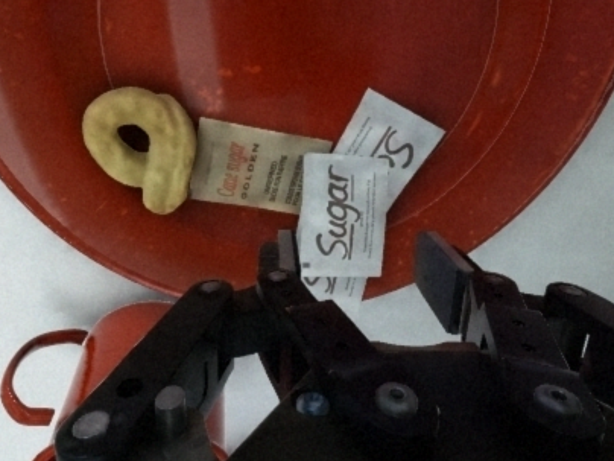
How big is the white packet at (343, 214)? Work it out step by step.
Actual size ≈ 6.2 cm
Edge pixels: (340, 276), (346, 155)
Size in pixels = √((346 − 340)² + (276 − 155)²) = 121 px
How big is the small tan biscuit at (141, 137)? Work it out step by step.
Actual size ≈ 4.8 cm
Edge pixels: (100, 95), (188, 184)
Size in pixels = √((188 − 100)² + (184 − 95)²) = 125 px
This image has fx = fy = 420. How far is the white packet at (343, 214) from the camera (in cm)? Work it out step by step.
Distance from the camera = focal length × actual size / size in pixels = 420 × 6.2 / 121 = 21.5 cm
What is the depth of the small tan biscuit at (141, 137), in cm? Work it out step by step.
Distance from the camera = focal length × actual size / size in pixels = 420 × 4.8 / 125 = 16.1 cm
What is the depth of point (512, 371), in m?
0.074
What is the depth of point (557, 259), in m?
0.256
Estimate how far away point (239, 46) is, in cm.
17.0
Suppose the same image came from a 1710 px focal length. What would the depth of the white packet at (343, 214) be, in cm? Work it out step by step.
Distance from the camera = focal length × actual size / size in pixels = 1710 × 6.2 / 121 = 87.6 cm
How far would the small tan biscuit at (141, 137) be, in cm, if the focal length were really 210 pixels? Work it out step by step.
Distance from the camera = focal length × actual size / size in pixels = 210 × 4.8 / 125 = 8.1 cm
